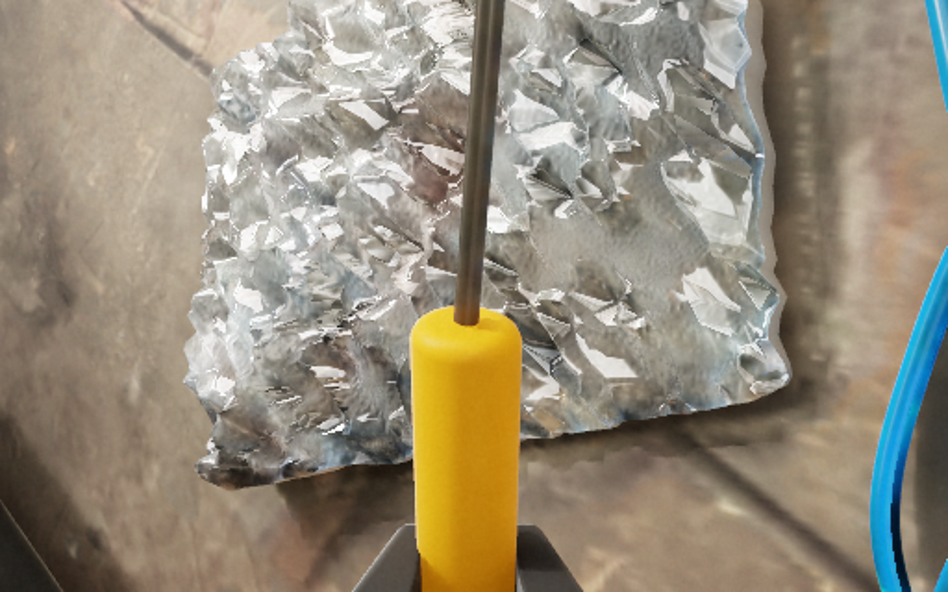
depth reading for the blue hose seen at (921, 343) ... 0.30 m
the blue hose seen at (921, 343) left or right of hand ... right
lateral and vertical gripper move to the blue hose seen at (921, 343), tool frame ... right by 0.15 m; down by 0.06 m
